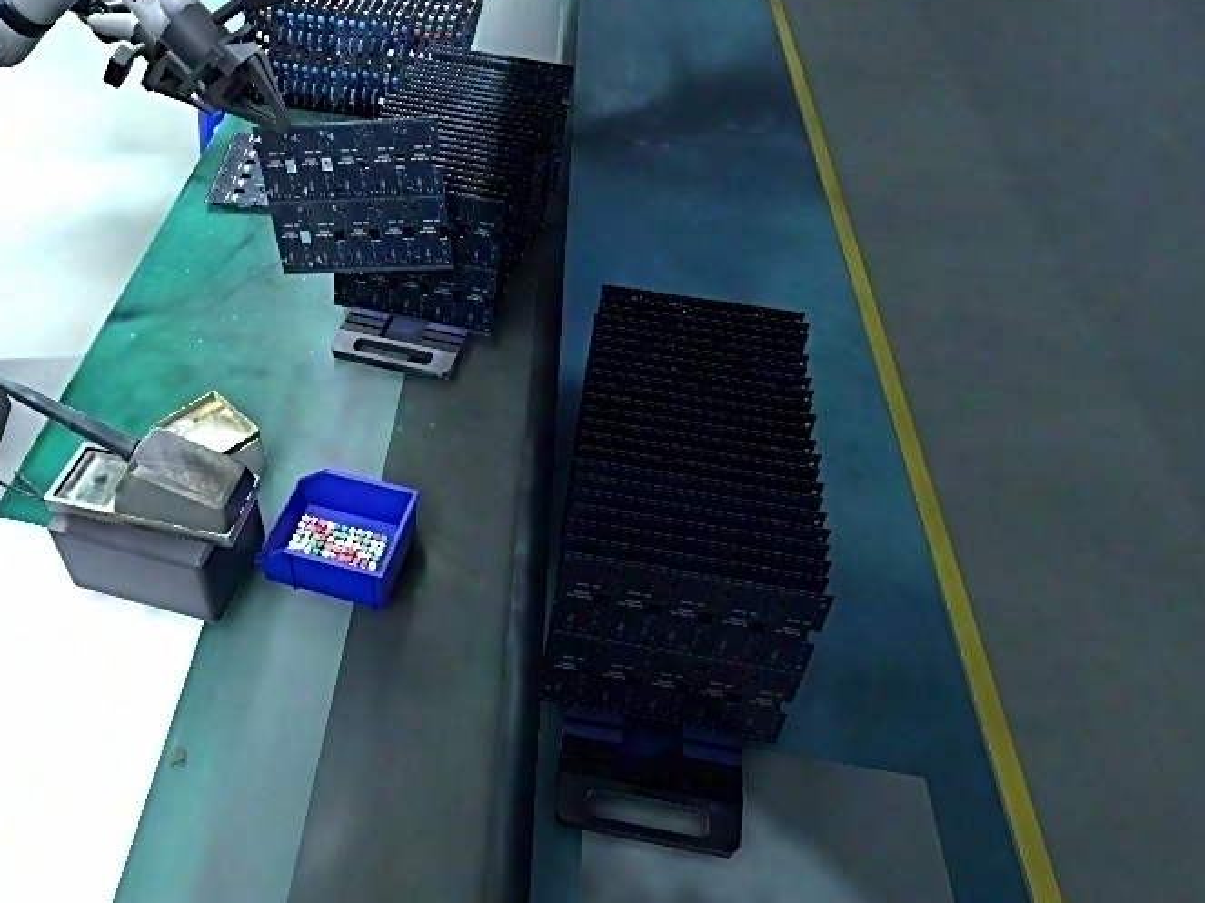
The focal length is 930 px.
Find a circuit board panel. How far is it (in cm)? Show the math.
Location: (398, 253)
Endpoints: (267, 202), (444, 192)
Span in the image = √((444 − 267)² + (202 − 192)²) = 177 px
Physical span ≈ 20.0 cm
Depth = focal length × physical span ÷ span in the image = 930 × 20.0 ÷ 177 = 105.1 cm
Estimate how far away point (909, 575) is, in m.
0.928
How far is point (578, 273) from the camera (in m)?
1.249
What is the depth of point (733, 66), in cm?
169.8
